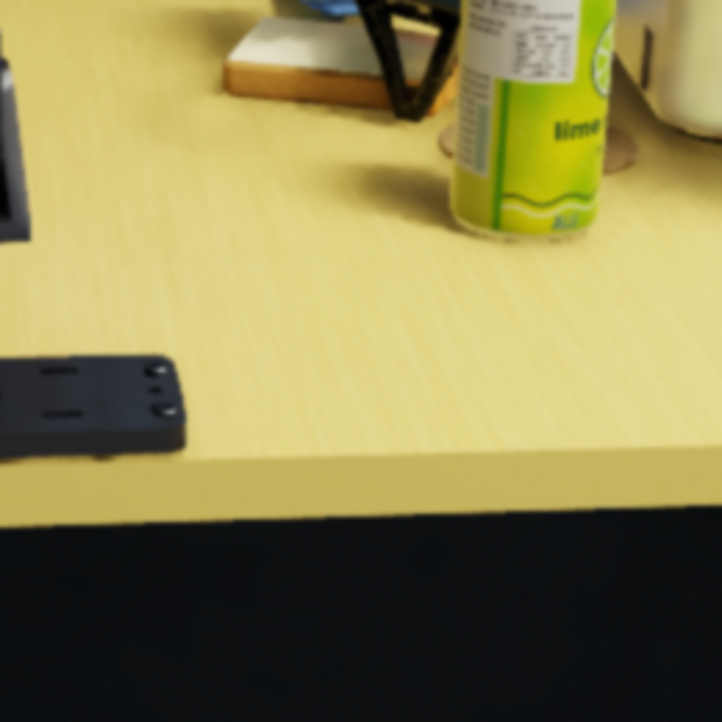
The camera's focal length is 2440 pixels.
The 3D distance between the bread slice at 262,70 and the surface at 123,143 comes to 0.11 meters.
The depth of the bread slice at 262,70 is 1.29 meters.
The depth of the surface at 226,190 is 1.16 meters.
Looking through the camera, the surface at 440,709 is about 1.99 meters away.
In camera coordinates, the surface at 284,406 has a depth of 0.93 meters.
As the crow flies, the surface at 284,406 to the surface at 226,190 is 0.25 meters.
